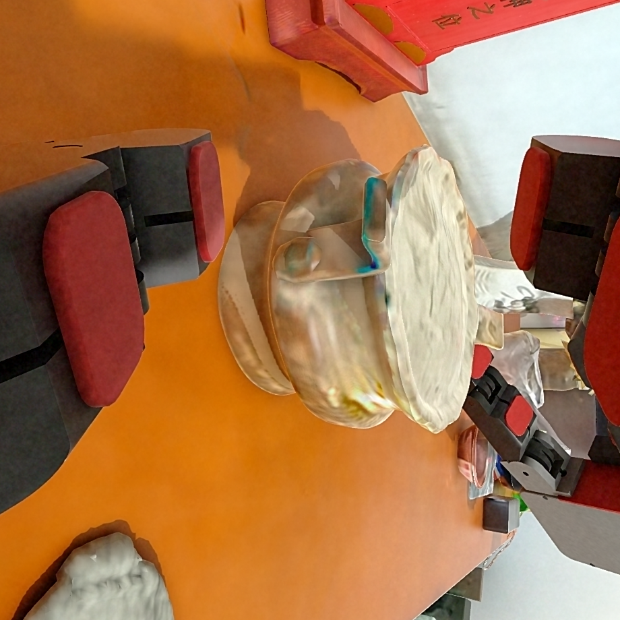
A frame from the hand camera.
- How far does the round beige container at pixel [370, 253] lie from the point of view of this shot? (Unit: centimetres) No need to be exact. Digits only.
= 19
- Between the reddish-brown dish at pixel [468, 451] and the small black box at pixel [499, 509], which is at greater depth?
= small black box
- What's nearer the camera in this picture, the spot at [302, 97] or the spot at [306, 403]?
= spot at [306, 403]
